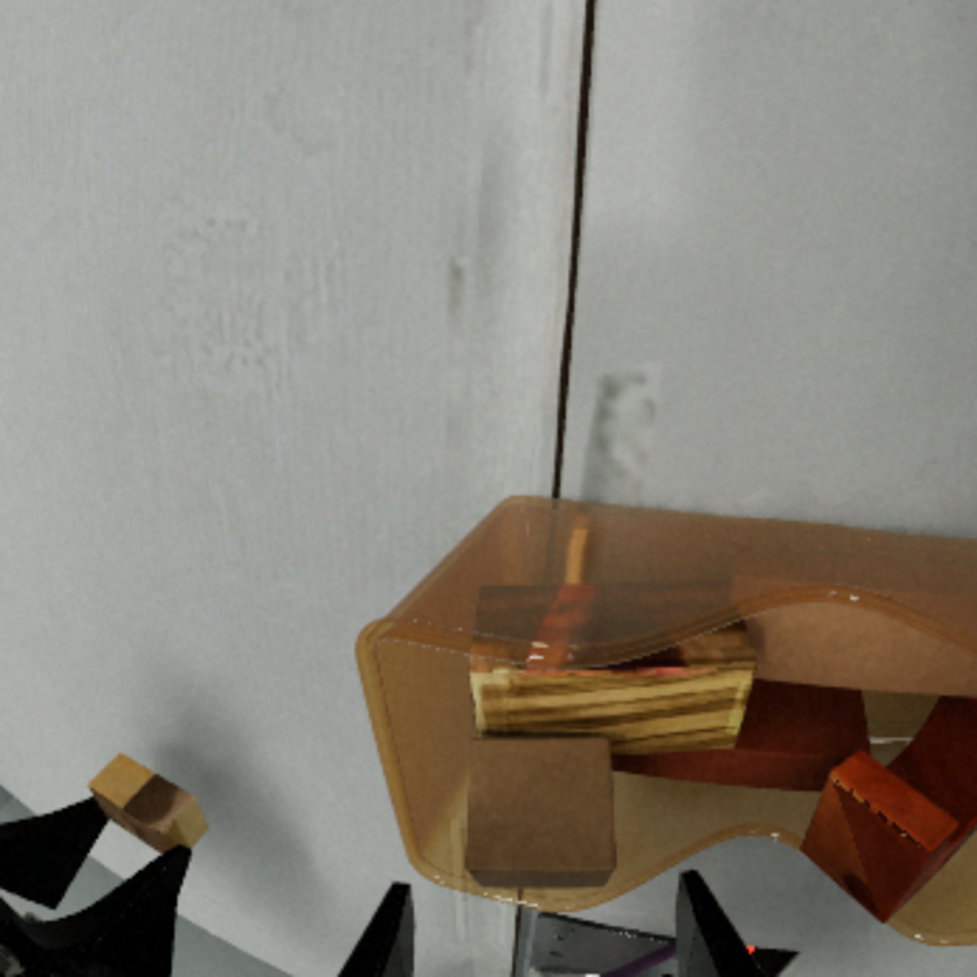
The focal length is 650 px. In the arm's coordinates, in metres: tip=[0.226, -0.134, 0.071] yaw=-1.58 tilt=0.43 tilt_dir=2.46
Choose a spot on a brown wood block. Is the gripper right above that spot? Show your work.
Brown wood block: at (541, 789)
Spot straight below the gripper: (567, 874)
Gap right in the image ≈ -0.008 m
Gap up in the image ≈ 0.010 m
Image right, in the arm's axes = (cos(yaw), sin(yaw)) = (cos(-1.58), sin(-1.58)) = (-0.009, -1.000)
Image up, in the arm's axes = (-sin(yaw), cos(yaw)) = (1.000, -0.009)
Move = gap right × image right + gap up × image up = -0.008 × (-0.009, -1.000) + 0.010 × (1.000, -0.009) = (0.010, 0.008) m
Target = tip + move = (0.226, -0.134) + (0.010, 0.008) = (0.236, -0.126) m
Length of the move = √(0.010² + 0.008²) = 0.013 m
Lined up (within 0.02 m)? 0.013 < 0.02, so yes
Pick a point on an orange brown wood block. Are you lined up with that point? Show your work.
Orange brown wood block: at (857, 823)
Spot straight below the gripper: (567, 874)
Gap right in the image ≈ 0.057 m
Gap up in the image ≈ 0.007 m
Image right, in the arm's axes = (cos(yaw), sin(yaw)) = (cos(-1.58), sin(-1.58)) = (-0.009, -1.000)
Image up, in the arm's axes = (-sin(yaw), cos(yaw)) = (1.000, -0.009)
Move = gap right × image right + gap up × image up = 0.057 × (-0.009, -1.000) + 0.007 × (1.000, -0.009) = (0.006, -0.057) m
Target = tip + move = (0.226, -0.134) + (0.006, -0.057) = (0.232, -0.191) m
Length of the move = √(0.006² + (-0.057)²) = 0.057 m
Lined up (within 0.02 m)? 0.057 ≥ 0.02, so no
